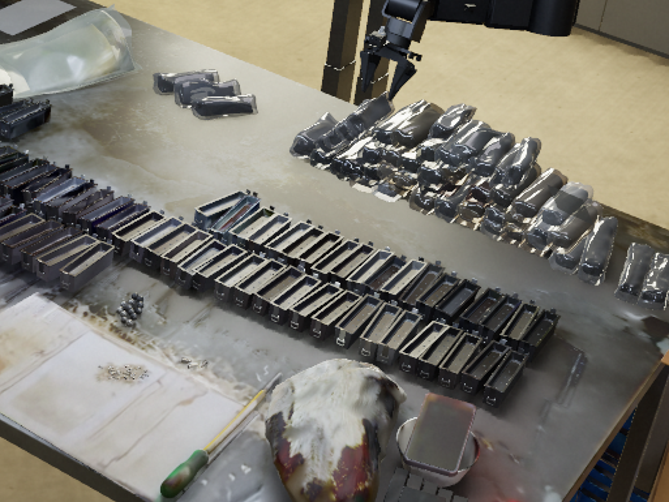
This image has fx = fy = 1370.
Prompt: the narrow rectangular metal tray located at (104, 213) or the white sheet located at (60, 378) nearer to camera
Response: The white sheet is closer to the camera.

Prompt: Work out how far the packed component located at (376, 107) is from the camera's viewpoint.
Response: 2.63 m from the camera.

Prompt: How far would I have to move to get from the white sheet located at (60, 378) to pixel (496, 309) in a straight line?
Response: approx 0.74 m

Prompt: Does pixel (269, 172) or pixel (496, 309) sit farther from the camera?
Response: Pixel (269, 172) sits farther back.

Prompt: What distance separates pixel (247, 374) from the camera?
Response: 2.14 m.

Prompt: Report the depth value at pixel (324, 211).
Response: 2.57 m, roughly.

